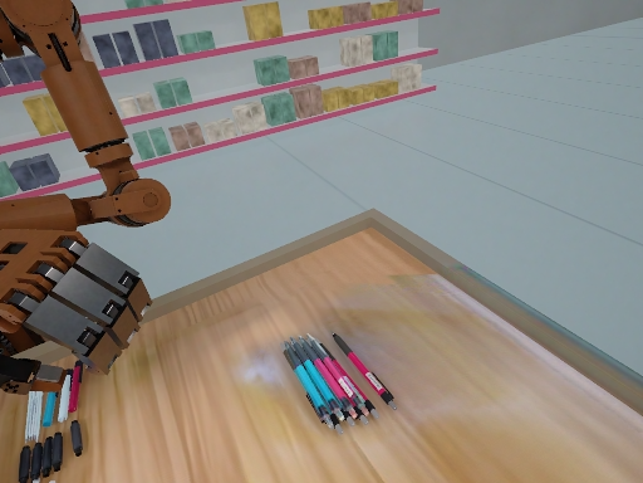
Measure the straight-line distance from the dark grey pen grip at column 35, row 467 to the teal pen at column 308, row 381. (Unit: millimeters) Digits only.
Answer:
316
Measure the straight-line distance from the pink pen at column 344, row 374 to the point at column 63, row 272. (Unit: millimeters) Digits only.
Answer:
343
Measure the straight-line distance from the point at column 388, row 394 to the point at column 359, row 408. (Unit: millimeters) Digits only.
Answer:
39
